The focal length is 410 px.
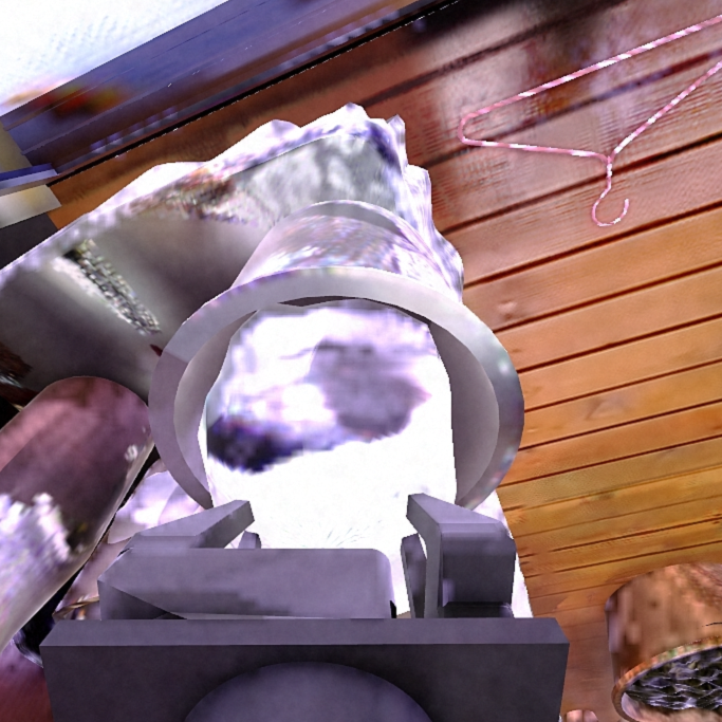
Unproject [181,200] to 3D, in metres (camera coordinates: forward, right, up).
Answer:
(0.315, -0.141, 0.127)

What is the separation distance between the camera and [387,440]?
0.472 ft

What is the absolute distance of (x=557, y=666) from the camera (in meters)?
0.08

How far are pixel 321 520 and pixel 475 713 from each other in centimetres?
8.2

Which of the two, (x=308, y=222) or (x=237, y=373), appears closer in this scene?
(x=237, y=373)

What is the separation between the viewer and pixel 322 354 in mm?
155

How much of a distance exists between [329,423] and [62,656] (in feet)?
0.28

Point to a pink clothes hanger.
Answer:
(466, 117)

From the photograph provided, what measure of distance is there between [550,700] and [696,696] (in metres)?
1.53

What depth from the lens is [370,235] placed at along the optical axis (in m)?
0.23

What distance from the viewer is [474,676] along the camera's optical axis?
0.08 metres

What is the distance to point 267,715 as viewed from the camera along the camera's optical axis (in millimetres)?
72

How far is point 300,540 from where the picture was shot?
0.17 metres

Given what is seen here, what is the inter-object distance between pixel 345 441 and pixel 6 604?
288 millimetres

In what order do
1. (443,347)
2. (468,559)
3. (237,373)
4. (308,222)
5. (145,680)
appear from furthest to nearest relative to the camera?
(443,347)
(308,222)
(237,373)
(468,559)
(145,680)

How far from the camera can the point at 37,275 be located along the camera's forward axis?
34.6 cm

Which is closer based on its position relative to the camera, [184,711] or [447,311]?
[184,711]

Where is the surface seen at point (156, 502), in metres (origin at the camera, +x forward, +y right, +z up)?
(0.381, -0.190, -0.131)
